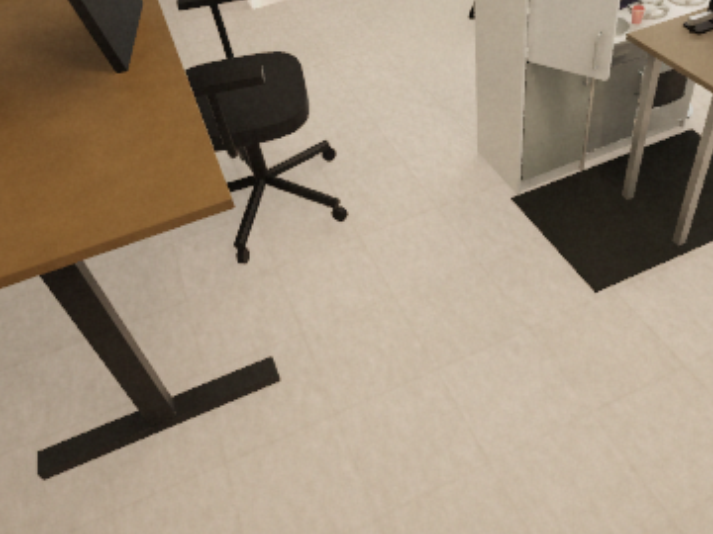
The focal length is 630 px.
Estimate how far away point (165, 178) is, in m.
1.372
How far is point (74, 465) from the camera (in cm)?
169.9
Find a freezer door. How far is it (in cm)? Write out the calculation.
Position in the image: (581, 2)
Edge pixels: (529, 15), (615, 27)
Size in the image = √((615 − 529)² + (27 − 15)²) = 87 px
Actual size ≈ 25.6 cm
Depth = focal length × actual size / size in the image = 630 × 25.6 / 87 = 185.4 cm
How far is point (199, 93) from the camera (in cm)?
172.5
